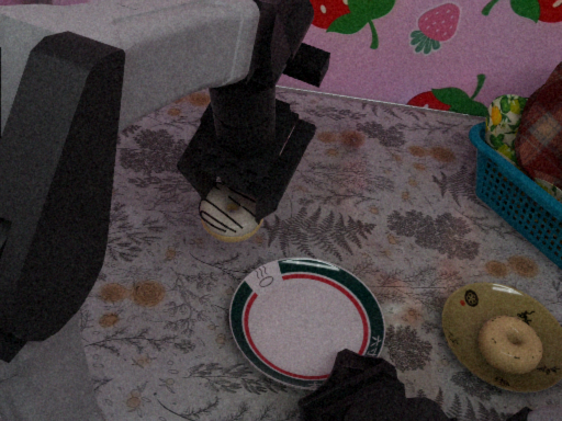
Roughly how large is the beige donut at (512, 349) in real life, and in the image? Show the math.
Real size ~ 6.8 cm
Edge pixels: (490, 364), (530, 325)
Size in the image = sqrt((530 - 490)**2 + (364 - 325)**2) = 56 px
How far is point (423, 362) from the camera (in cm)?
69.5
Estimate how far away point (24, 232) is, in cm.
22.5
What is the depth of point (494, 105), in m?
0.865
